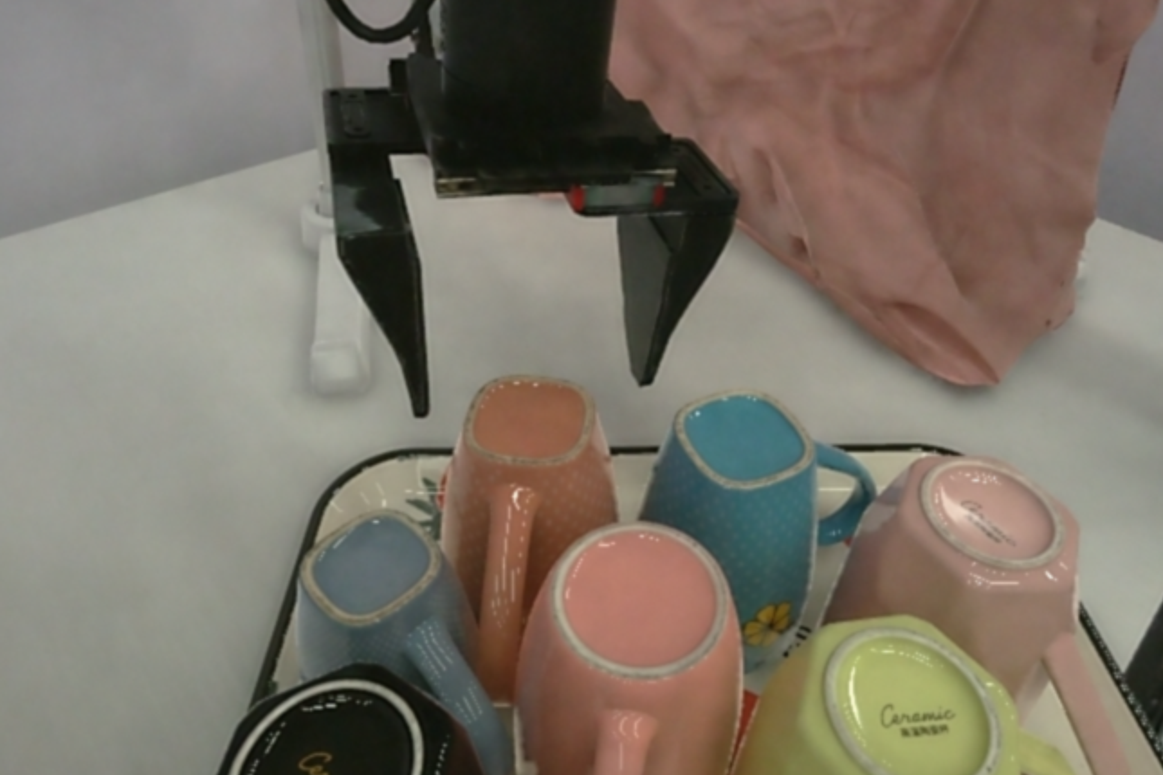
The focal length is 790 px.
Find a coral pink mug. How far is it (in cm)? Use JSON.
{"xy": [641, 626], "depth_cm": 24.4}
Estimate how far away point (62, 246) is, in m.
0.582
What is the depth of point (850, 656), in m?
0.228
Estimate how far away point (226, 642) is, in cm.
34.3
